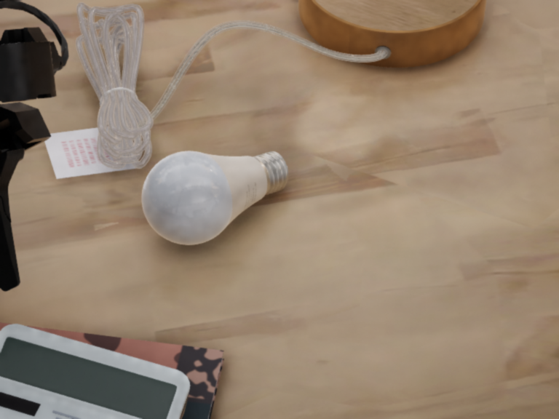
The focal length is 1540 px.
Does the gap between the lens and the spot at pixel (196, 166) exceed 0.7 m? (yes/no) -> yes
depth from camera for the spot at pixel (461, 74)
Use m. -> around 1.104 m
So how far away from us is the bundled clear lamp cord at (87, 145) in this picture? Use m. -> around 1.047 m
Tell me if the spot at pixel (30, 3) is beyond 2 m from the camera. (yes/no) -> no
